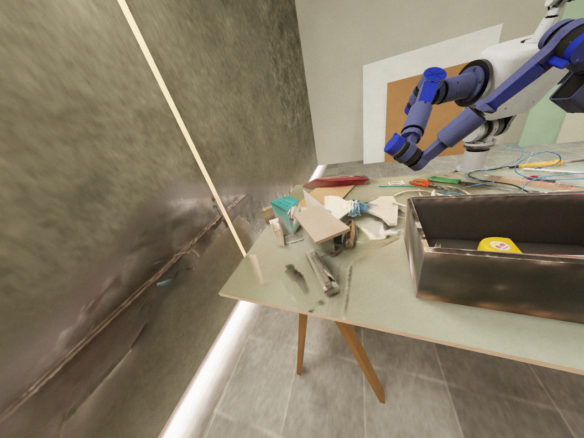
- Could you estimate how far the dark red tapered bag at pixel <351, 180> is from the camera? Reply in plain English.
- 0.975 m from the camera.
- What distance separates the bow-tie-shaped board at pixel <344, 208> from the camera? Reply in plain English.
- 0.715 m.
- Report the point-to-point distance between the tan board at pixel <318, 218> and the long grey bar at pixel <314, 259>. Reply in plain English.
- I get 0.152 m.
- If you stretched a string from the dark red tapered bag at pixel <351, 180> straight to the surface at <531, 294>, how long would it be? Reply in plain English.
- 0.745 m or so.
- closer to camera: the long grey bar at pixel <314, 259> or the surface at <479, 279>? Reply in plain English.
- That would be the surface at <479, 279>.
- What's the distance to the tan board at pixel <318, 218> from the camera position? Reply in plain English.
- The tan board at pixel <318, 218> sits about 0.615 m away.
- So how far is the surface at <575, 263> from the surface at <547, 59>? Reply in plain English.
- Approximately 0.462 m.
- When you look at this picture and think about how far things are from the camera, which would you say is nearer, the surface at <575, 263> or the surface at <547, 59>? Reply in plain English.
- The surface at <575, 263> is in front.
